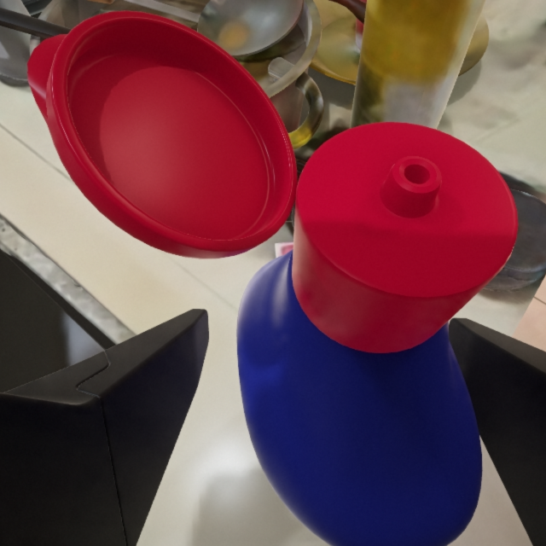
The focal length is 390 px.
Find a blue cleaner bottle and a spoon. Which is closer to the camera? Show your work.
Blue cleaner bottle: pixel (338, 340), depth ≈ 5.6 cm
Spoon: pixel (48, 32), depth ≈ 29.0 cm
Depths: 5.6 < 29.0
Closer to the camera: blue cleaner bottle
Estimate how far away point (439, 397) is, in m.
0.063
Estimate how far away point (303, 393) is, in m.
0.065
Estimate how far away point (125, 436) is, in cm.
6.7
